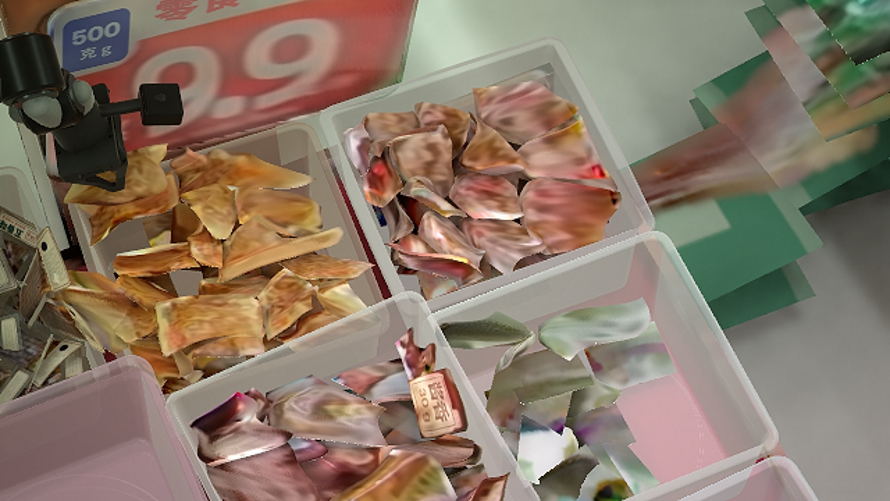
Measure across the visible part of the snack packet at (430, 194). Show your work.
True size ≈ 7.2 cm
Endpoints: (406, 182), (462, 210)
Size in pixels = √((462 - 406)² + (210 - 182)²) = 63 px
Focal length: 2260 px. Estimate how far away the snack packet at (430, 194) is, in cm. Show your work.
Distance = focal length × true size / size in pixels = 2260 × 7.2 / 63 = 258.3 cm
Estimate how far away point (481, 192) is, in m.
2.571
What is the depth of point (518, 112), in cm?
262.9
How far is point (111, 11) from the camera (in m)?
2.370
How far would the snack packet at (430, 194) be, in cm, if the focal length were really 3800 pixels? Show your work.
Distance = focal length × true size / size in pixels = 3800 × 7.2 / 63 = 434.3 cm
